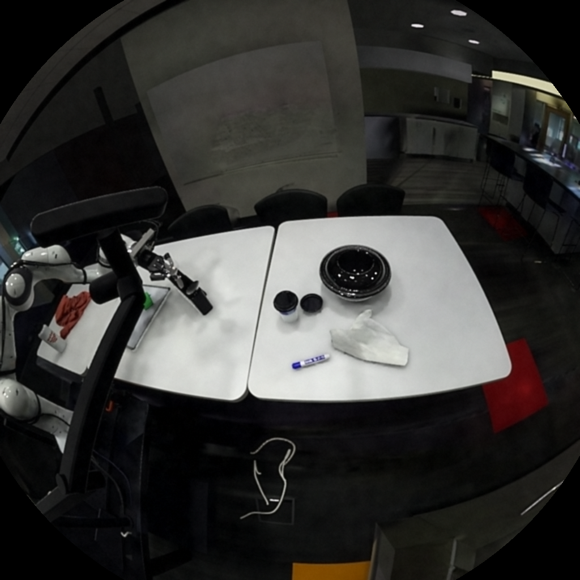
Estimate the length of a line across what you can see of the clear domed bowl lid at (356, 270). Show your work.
Real span ≈ 25.1 cm
Endpoints: (319, 270), (390, 270)
Apparent span = 390 - 319 = 71 px
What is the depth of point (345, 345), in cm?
67.3
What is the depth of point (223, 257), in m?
1.113
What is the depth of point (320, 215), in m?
1.377
